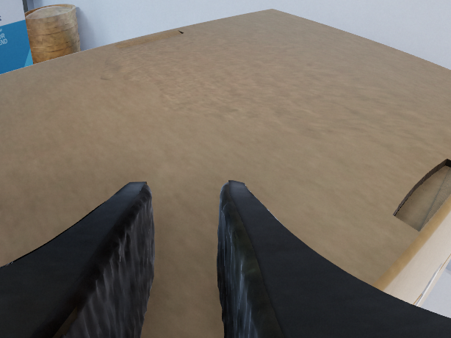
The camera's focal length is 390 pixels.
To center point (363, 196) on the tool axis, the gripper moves 7cm right and 3cm down.
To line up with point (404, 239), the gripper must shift right.
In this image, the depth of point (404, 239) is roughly 13cm.
